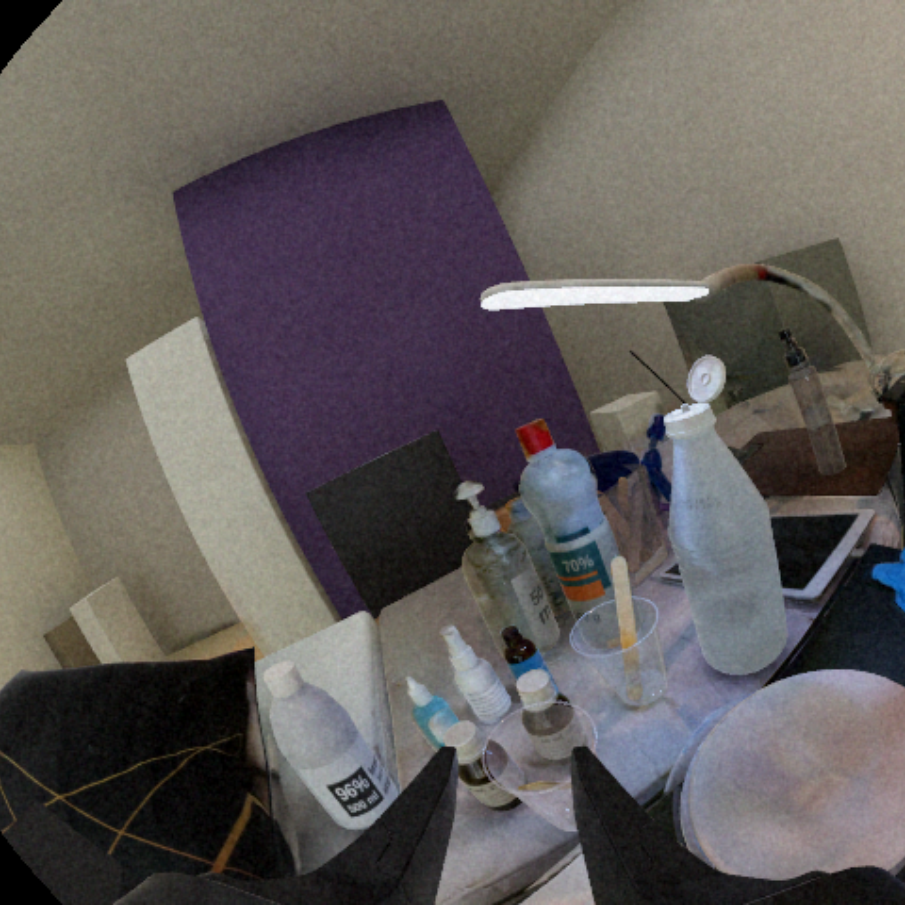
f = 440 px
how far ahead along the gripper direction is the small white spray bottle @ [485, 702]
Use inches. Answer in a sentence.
For the fingertips to be even with the small white spray bottle @ [485, 702], the arm must advance 10.0 inches.

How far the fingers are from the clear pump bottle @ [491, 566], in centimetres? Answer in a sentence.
The Euclidean distance from the gripper fingertips to the clear pump bottle @ [491, 566] is 35.8 centimetres.

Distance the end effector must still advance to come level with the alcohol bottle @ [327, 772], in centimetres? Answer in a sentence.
Depth-wise, along the approach, the alcohol bottle @ [327, 772] lies in front of the fingers by 13.9 centimetres.

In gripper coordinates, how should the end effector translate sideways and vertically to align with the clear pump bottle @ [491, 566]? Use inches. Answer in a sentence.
To center the clear pump bottle @ [491, 566] on the tool axis, the gripper moves 0.9 inches left and 3.1 inches down.

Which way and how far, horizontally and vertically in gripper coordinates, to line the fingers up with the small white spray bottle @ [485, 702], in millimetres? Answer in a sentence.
To line the gripper up with the small white spray bottle @ [485, 702] in its own frame, it should move 27 millimetres left and 188 millimetres down.

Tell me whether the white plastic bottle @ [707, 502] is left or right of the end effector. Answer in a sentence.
Horizontally, the white plastic bottle @ [707, 502] is offset from the gripper to the right.

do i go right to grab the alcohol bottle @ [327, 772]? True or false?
false

